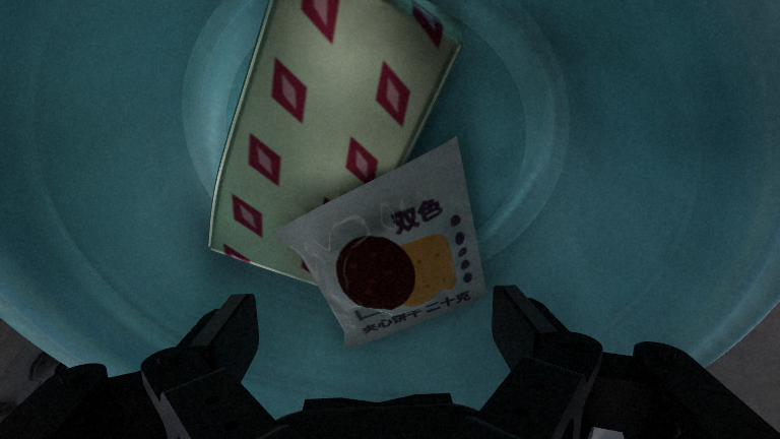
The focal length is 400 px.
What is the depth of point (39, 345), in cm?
14.4
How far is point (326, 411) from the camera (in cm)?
8.0
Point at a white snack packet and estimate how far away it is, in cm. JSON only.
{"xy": [404, 261], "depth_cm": 18.1}
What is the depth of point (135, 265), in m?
0.17
